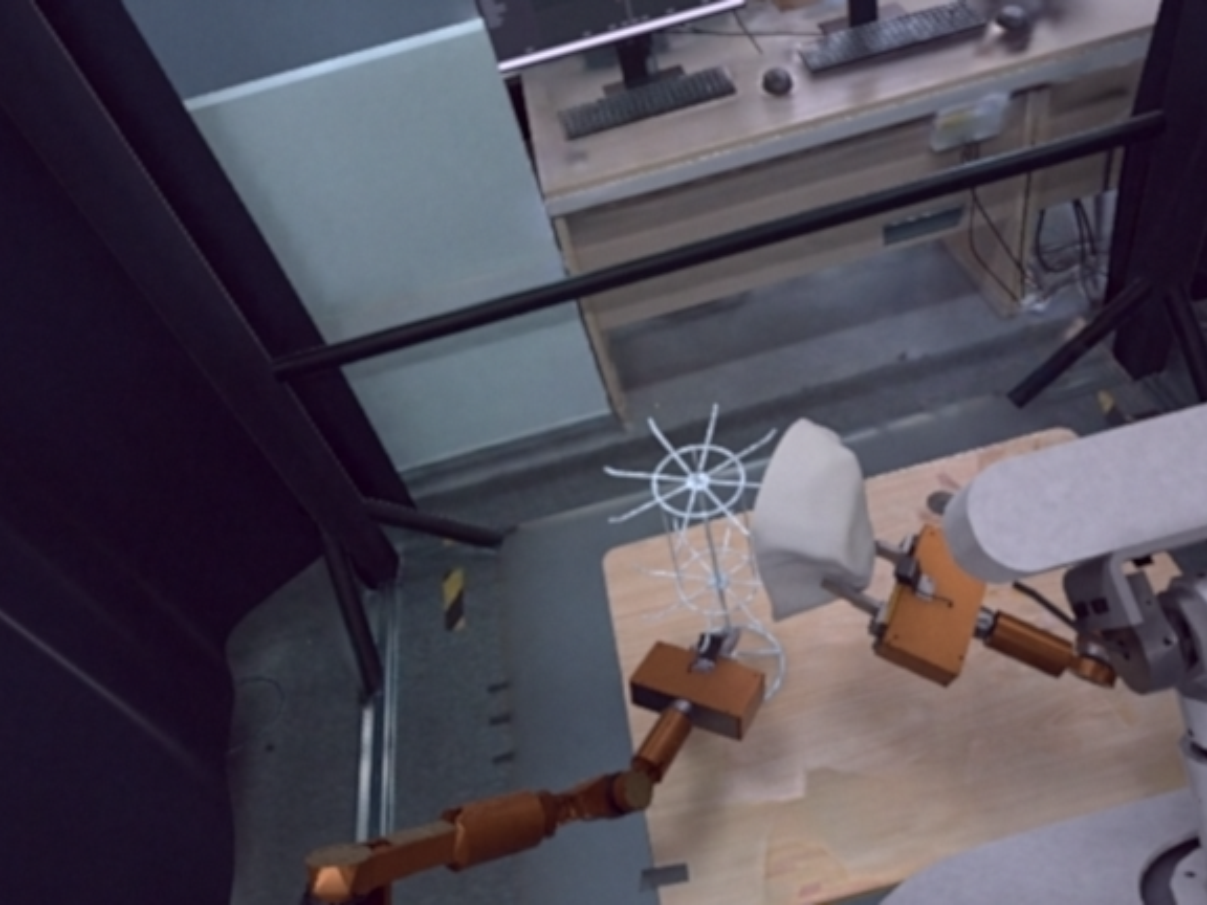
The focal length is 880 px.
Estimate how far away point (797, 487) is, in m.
0.92
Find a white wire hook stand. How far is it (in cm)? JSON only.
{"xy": [721, 581], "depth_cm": 112.2}
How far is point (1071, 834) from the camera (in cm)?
39.9
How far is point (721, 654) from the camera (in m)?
1.15
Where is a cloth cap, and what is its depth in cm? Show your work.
Position in the image: (801, 499)
Edge pixels: (750, 530), (867, 501)
Size in pixels = √((867 − 750)² + (530 − 501)²) = 121 px
True size ≈ 13.2 cm
Depth = focal length × true size / size in pixels = 880 × 13.2 / 121 = 96.0 cm
